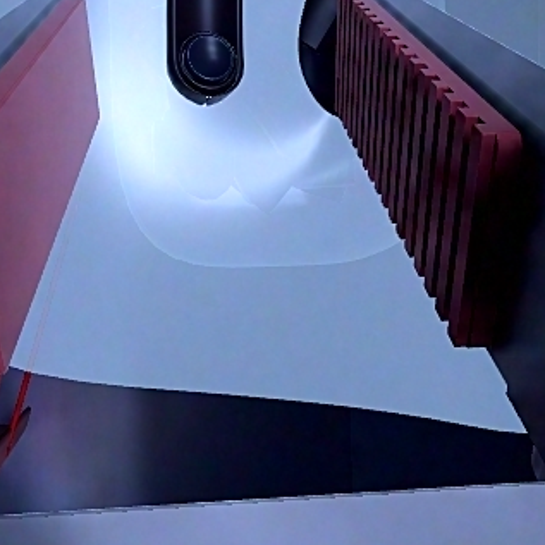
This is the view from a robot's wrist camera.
camera depth of the small round black button at pixel (198, 62) ... 22.5 centimetres.
depth reading for point (61, 164) ... 9.1 centimetres.
depth at point (289, 482) ... 99.6 centimetres.
